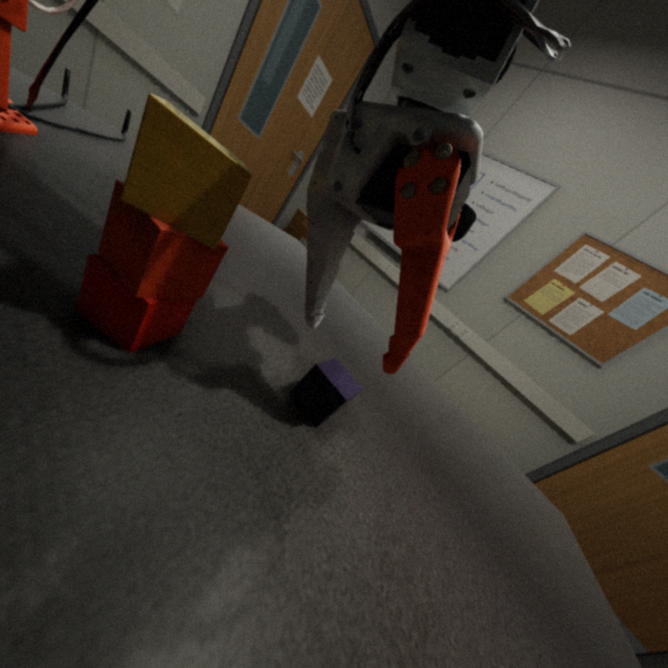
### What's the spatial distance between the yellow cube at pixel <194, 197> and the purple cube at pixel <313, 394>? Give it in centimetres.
11.0

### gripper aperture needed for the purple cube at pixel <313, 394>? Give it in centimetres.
4.0

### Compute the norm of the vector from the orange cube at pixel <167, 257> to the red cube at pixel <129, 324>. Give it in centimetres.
3.5

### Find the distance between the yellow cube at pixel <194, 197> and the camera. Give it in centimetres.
7.6

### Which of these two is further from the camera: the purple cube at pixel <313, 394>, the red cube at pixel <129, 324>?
purple cube

